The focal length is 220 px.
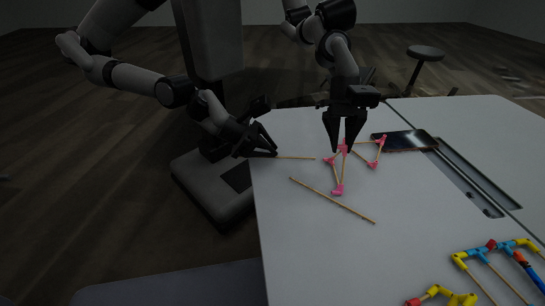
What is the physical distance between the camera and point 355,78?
16.12 inches

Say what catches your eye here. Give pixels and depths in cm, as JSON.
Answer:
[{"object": "black phone", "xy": [421, 142], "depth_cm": 59.8}]

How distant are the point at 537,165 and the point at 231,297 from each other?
31.78 inches

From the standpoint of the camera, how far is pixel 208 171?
1.10 meters

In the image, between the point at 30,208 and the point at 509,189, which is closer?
the point at 509,189

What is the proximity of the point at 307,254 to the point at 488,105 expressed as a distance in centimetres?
87.9

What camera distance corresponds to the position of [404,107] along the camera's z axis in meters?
0.76

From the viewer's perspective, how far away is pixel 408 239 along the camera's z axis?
1.318 ft

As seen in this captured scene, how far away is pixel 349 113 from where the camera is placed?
0.41 metres

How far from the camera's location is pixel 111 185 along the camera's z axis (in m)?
1.26

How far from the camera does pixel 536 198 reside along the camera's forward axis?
0.48m

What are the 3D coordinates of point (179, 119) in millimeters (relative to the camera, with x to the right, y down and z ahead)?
(-739, -269, 1778)

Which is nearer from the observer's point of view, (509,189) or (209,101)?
(209,101)

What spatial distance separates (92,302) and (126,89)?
46.6cm

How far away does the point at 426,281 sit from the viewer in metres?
0.35

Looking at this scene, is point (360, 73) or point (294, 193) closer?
point (294, 193)

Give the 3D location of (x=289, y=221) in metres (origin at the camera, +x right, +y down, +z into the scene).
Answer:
(0.033, 0.130, 0.423)

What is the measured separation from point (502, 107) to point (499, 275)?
710mm
